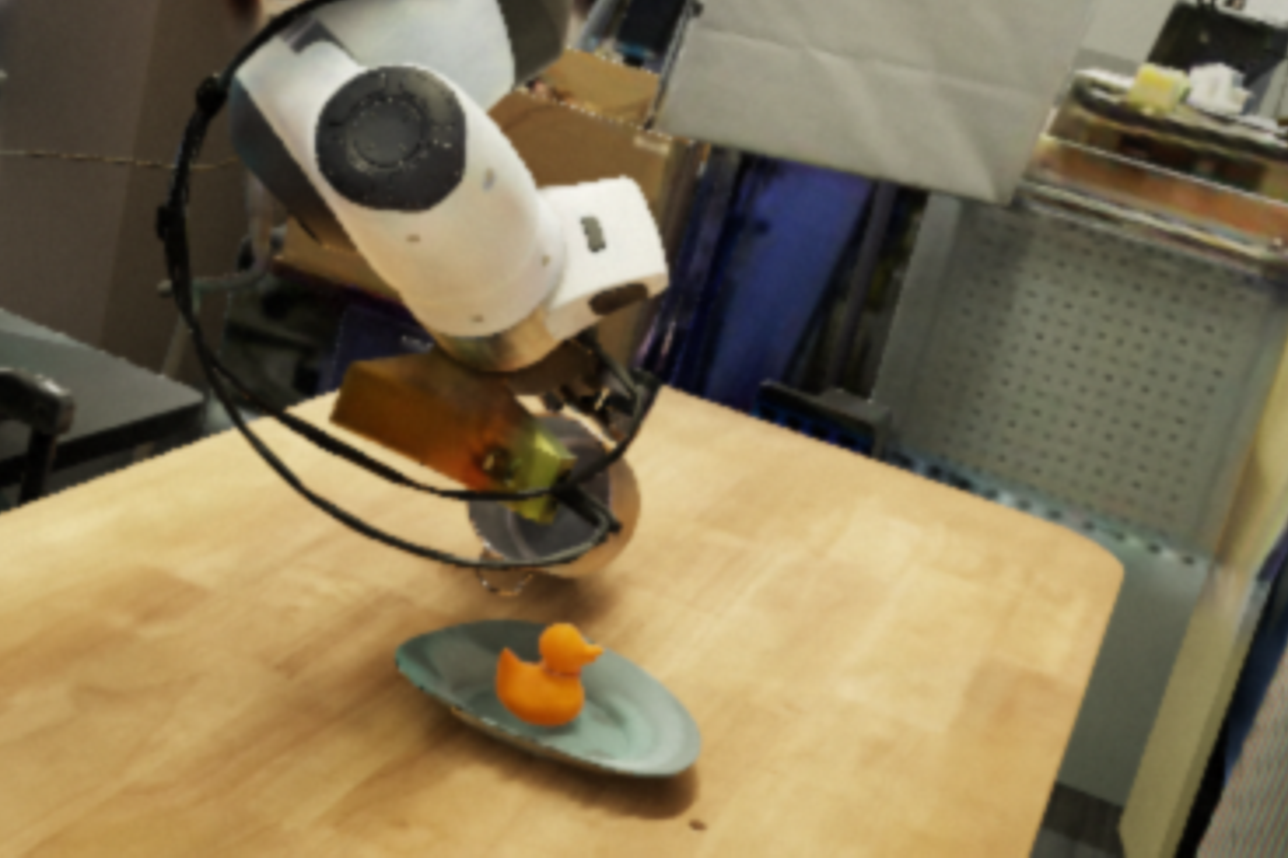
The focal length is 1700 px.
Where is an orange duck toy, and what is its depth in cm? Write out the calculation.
Location: (530, 702)
Opposite edges: (528, 720), (561, 623)
Span in pixels = √((561 - 528)² + (720 - 623)²) = 102 px
Physical span ≈ 5.2 cm
Distance from the camera = focal length · physical span / span in pixels = 1700 · 5.2 / 102 = 86.7 cm
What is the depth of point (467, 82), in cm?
83.3
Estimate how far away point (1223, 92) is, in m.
2.488
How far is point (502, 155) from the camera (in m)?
0.775
